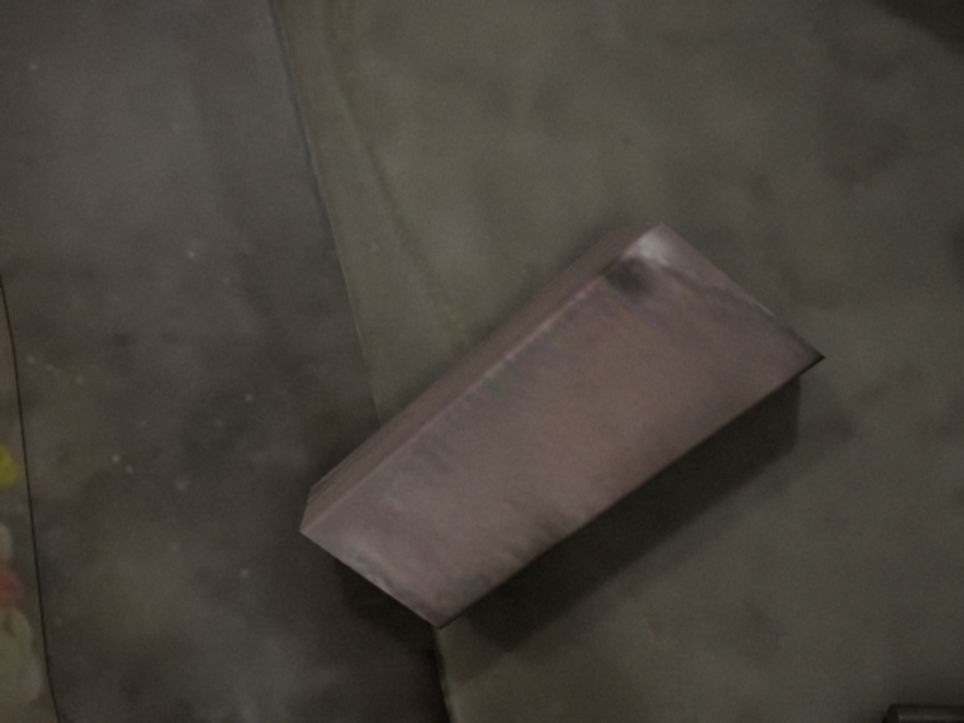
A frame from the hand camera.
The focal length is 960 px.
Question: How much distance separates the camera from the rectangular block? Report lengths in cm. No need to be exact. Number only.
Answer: 29

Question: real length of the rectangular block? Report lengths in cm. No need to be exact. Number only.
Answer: 14

